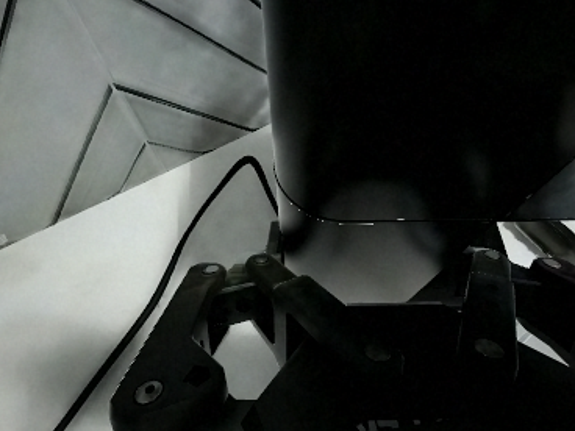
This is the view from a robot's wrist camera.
For the log: distance between the black power cord seen at (105, 369) and point (147, 150) (m)? A rough figure will do. Use a full sentence.

The actual distance between the black power cord seen at (105, 369) and point (147, 150) is close to 0.18 meters.

Say the depth of the black power cord seen at (105, 369). I need it in m. A rough figure will do. Use a full sentence.

The camera sees the black power cord seen at (105, 369) at a depth of 0.22 meters.

Quick one: depth of point (427, 202) (m)? A rough figure will do. Use a full sentence.

The range from the camera to point (427, 202) is 0.09 meters.

Checking: how far is point (471, 278) from my camera right now (m)? A rough figure will do. Use a full sentence.

The camera sees point (471, 278) at a depth of 0.10 meters.

depth check: point (147, 150) vs point (53, 411), which is farther
Use a full sentence.

Of point (147, 150) and point (53, 411), the one with the larger depth is point (147, 150).

